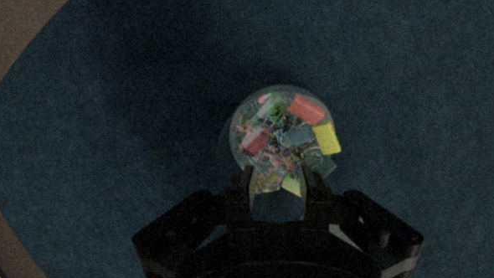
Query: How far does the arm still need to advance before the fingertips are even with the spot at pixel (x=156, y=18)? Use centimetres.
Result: Approximately 5.8 cm.
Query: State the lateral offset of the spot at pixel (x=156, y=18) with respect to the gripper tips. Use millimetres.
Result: Left by 113 mm.
